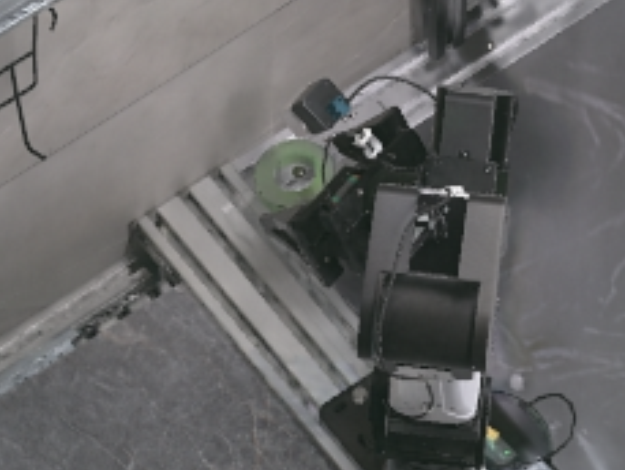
camera depth of the surface at (533, 386): 4.31 m
viewer distance to the surface at (533, 105): 4.43 m
the surface at (17, 255) distance from viewpoint: 4.30 m
